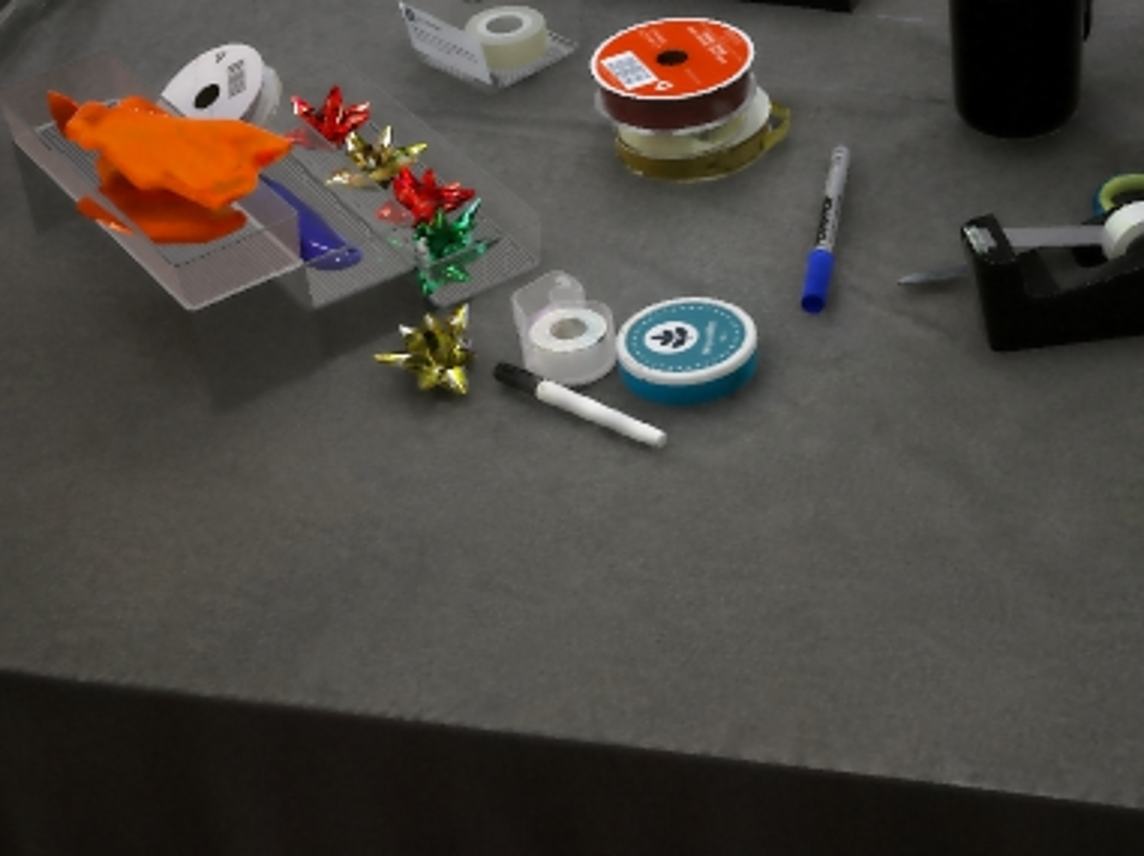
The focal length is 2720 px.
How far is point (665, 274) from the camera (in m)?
1.58
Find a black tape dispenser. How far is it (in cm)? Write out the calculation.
Pixel: (1100, 259)
Endpoints: (1105, 210), (1131, 336)
Size in the image = sqrt((1131 - 1105)^2 + (336 - 210)^2) = 129 px
Actual size ≈ 7.2 cm
Depth = focal length * actual size / size in the image = 2720 * 7.2 / 129 = 151.8 cm
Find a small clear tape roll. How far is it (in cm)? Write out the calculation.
Pixel: (587, 346)
Endpoints: (522, 340), (611, 316)
Size in the image = sqrt((611 - 522)^2 + (340 - 316)^2) = 92 px
Actual size ≈ 5.4 cm
Depth = focal length * actual size / size in the image = 2720 * 5.4 / 92 = 159.7 cm
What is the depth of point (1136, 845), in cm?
121.2
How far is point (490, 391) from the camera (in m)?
1.50
